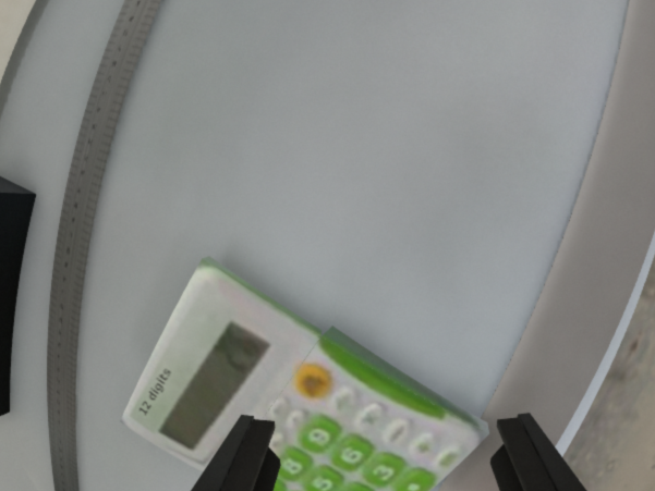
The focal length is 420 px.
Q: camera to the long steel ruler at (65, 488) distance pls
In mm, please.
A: 272 millimeters
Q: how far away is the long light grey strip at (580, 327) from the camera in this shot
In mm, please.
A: 168 millimeters
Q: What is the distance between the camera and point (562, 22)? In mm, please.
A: 158 millimeters
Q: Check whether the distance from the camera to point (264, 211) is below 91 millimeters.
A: no
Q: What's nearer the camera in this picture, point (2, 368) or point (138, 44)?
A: point (138, 44)
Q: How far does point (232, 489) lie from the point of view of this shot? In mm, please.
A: 103 millimeters
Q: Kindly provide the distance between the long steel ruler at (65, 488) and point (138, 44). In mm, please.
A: 350 millimeters
